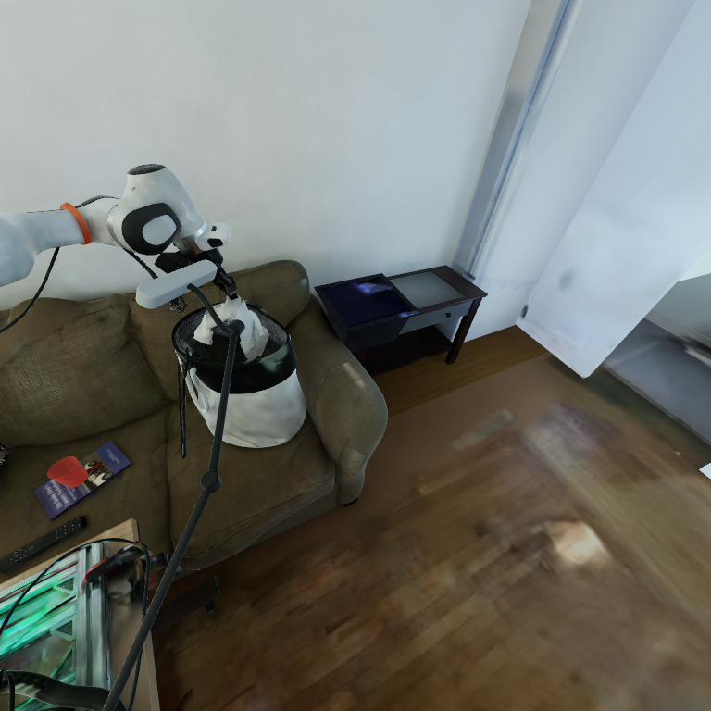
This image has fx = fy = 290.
The camera is separated from point column 393, row 0 by one hundred five centimetres.
The red cup at column 59, row 471 appears at a camera distance of ninety-five centimetres.
Seen from the camera, of point column 130, row 657 and the purple book at column 106, row 458 the further one is the purple book at column 106, row 458.
In this image, the depth of the dark grey remote at column 6, row 565 is roughly seventy-eight centimetres.
Of point column 435, row 330 and the dark bin at column 376, row 335, the shallower in depth is the dark bin at column 376, row 335.
In this photo, of point column 311, row 620 and point column 444, row 329, the one closer to the camera is point column 311, row 620.
From the viewpoint of this photo, point column 68, row 69 is eighty-three centimetres away.
Point column 545, row 543 appears at a camera distance of one hundred thirty-six centimetres.
